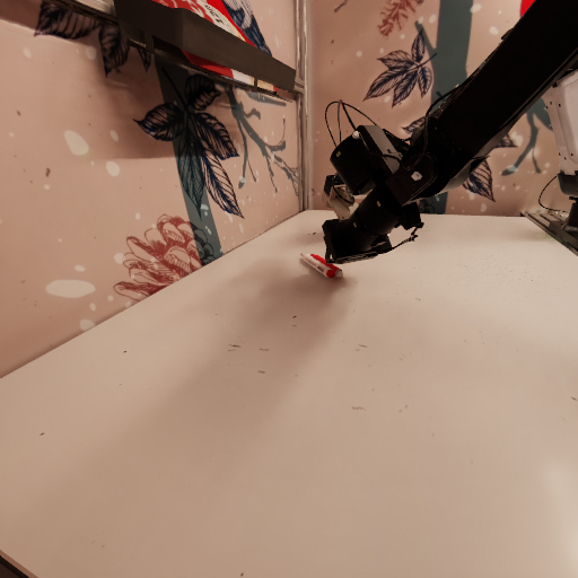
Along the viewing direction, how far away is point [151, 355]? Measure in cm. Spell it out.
thirty-seven centimetres
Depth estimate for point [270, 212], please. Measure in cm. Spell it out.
one hundred two centimetres
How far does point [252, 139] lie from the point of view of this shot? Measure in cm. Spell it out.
eighty-seven centimetres
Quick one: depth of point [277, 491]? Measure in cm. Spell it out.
twenty-one centimetres
